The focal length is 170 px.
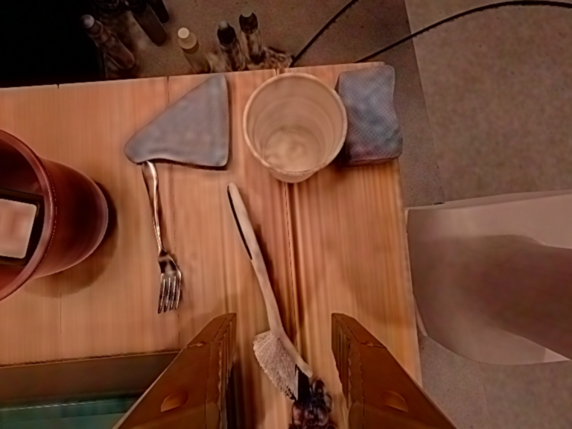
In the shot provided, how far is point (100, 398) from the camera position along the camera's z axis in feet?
0.45

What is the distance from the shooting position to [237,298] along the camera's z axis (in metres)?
0.22

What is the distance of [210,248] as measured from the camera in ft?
0.72

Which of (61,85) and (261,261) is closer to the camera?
(261,261)

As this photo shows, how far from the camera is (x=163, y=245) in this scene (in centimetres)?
22.1

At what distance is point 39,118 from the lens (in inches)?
8.95

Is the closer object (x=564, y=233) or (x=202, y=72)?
(x=564, y=233)

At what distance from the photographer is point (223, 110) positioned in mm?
222

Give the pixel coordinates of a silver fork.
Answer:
[171, 275]

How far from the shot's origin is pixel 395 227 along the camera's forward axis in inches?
8.78

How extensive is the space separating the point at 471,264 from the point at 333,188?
375 mm

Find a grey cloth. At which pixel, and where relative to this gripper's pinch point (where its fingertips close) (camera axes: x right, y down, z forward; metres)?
(188, 142), offset (-0.125, -0.172, 0.098)

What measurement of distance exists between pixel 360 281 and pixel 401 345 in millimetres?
94

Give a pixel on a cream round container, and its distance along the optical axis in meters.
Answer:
(310, 123), 0.207 meters

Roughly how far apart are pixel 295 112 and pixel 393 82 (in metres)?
0.12

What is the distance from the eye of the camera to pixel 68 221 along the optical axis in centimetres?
16.3

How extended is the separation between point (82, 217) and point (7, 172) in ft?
0.36

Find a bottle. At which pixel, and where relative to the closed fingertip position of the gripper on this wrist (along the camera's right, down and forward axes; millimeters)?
(103, 42), offset (-639, -683, 476)

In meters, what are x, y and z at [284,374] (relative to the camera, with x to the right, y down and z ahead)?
(-0.001, 0.152, 0.162)

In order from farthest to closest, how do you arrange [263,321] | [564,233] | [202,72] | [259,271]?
[202,72] → [564,233] → [263,321] → [259,271]

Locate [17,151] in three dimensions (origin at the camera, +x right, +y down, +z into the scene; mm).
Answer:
(-260, -61, 164)
